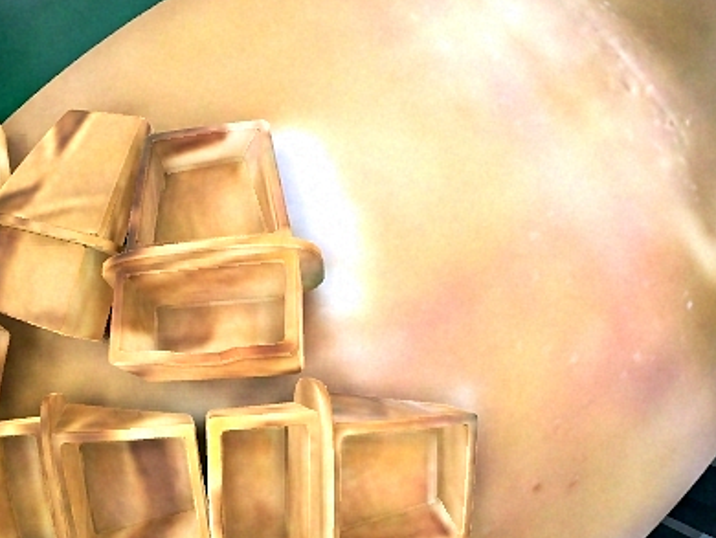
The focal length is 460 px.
Query: For this image, determine the depth of the brown tray at <410, 472>.
Result: 15.4 centimetres
Query: how far away is the brown hollow box at <208, 232> from the camera in this shot
Result: 16.2 centimetres
Query: At what distance from the camera does the spot at <353, 529> appear?
Result: 14.6 centimetres
Query: Does the spot at <212, 430> appear closer to the camera than the spot at <700, 463> in this picture? Yes or no?
Result: Yes
Query: Pick the farther one: the spot at <19, 250> or the spot at <562, 382>.
Result: The spot at <562, 382>
